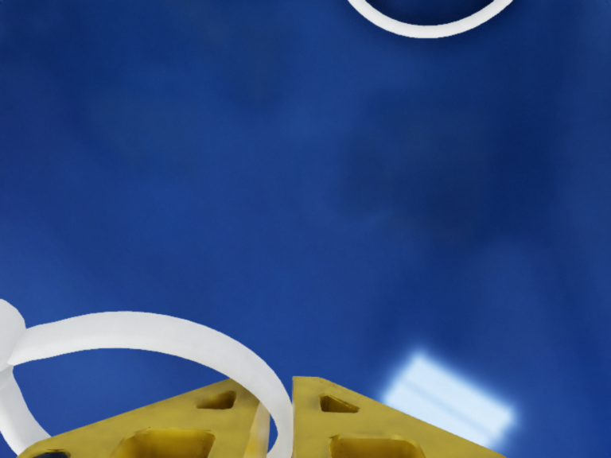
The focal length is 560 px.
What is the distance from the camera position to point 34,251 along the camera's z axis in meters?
0.179

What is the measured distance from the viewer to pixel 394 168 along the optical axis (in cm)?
13.9

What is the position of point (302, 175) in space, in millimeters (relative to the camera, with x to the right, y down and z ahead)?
(-1, -14, 146)

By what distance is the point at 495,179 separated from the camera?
133mm

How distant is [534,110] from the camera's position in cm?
12.6

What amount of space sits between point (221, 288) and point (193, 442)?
0.311ft

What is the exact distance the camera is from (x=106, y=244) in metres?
0.171

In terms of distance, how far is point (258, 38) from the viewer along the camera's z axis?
0.137 metres

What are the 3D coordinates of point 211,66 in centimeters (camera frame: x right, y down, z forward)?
(-2.4, -4.1, 14.2)

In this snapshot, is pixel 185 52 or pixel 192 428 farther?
pixel 185 52

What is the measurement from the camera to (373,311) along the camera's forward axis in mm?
155

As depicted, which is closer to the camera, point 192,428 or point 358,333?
point 192,428

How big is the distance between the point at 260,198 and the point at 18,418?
0.082 meters

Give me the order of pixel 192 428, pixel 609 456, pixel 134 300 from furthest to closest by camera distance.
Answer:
pixel 134 300
pixel 609 456
pixel 192 428

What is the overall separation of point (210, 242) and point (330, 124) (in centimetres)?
4.9

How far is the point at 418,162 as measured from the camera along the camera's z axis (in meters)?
0.137

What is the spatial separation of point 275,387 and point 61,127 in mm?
115

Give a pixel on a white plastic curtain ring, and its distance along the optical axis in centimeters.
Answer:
[188, 332], 7.5 centimeters
